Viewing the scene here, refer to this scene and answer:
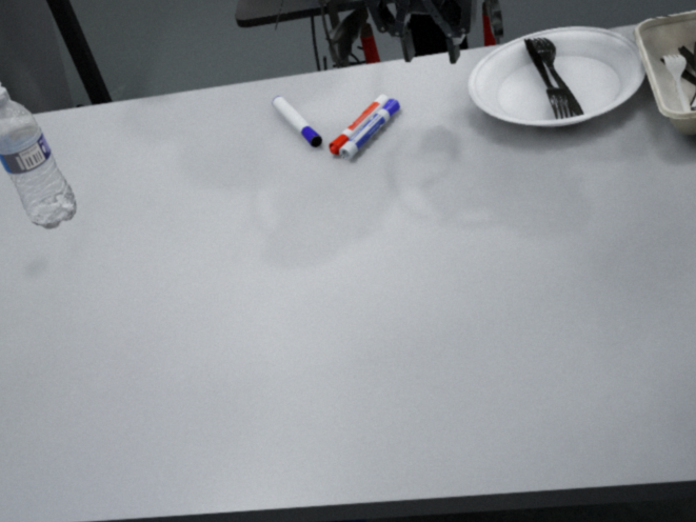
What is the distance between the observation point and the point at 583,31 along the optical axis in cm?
144.5

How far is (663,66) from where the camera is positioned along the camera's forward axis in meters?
1.386

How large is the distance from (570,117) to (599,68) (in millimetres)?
110

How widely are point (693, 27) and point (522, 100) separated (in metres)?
0.236

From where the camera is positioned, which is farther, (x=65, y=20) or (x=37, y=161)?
(x=65, y=20)

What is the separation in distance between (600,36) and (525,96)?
0.440 feet

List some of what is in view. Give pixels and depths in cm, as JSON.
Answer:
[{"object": "white marker", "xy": [294, 120], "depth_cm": 145.3}, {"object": "clear water bottle", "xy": [17, 136], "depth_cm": 131.4}, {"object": "black plastic fork", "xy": [545, 56], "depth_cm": 141.2}]

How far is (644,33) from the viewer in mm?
1391

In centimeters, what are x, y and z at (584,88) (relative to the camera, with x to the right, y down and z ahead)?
(30.5, -22.2, 138.9)

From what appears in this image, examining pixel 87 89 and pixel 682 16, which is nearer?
pixel 682 16

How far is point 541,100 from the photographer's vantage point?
1.390m

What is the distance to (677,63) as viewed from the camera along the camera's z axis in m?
1.360

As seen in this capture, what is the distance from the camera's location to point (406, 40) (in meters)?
1.347

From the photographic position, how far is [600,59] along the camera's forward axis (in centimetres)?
142.5

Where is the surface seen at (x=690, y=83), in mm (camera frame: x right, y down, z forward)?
(428, -222, 1349)

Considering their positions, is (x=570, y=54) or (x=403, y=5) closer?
(x=403, y=5)

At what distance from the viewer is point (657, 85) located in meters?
1.278

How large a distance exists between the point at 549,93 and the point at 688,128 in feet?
0.602
